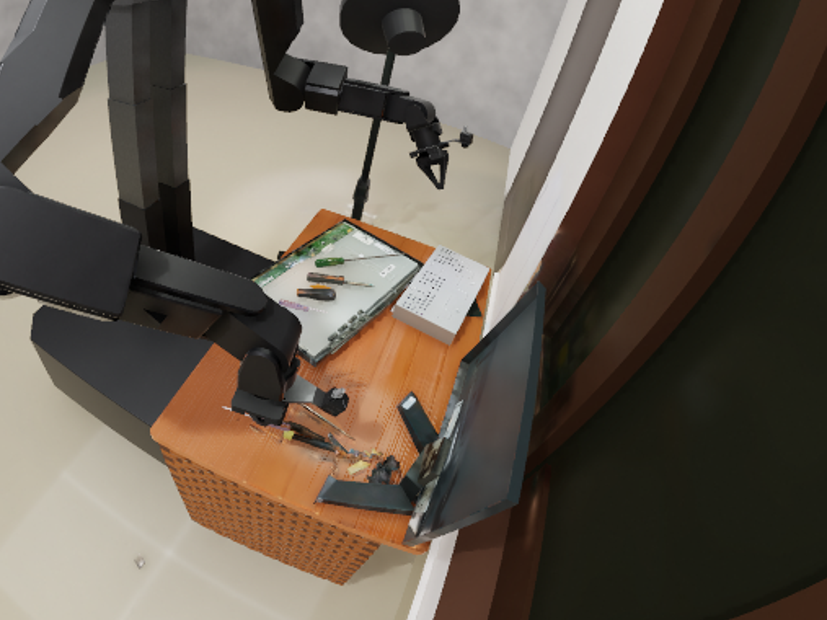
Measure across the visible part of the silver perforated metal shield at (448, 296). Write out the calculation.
Physical size ≈ 13.0 cm
Endpoints: (414, 278), (469, 307)
Size in pixels = √((469 − 414)² + (307 − 278)²) = 62 px
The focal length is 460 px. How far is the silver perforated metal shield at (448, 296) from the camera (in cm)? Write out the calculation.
Distance = focal length × physical size / size in pixels = 460 × 13.0 / 62 = 96.5 cm
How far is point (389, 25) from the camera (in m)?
1.034
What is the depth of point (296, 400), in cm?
55.3
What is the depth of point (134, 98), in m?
0.673
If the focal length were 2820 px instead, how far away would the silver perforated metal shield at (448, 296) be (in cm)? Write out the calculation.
Distance = focal length × physical size / size in pixels = 2820 × 13.0 / 62 = 591.3 cm
